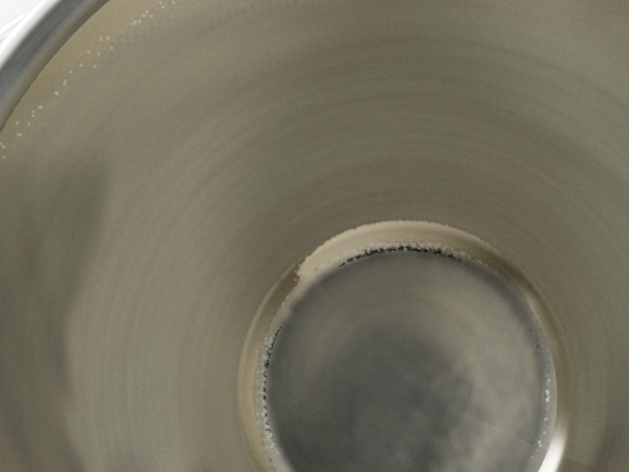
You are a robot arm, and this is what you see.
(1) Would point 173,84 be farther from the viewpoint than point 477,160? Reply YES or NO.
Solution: NO.
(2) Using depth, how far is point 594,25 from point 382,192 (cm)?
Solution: 5.0
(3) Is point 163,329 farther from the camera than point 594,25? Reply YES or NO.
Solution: YES.
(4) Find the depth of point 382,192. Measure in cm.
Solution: 10.7
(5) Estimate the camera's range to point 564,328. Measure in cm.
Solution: 10.4
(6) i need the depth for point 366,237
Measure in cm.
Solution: 11.3
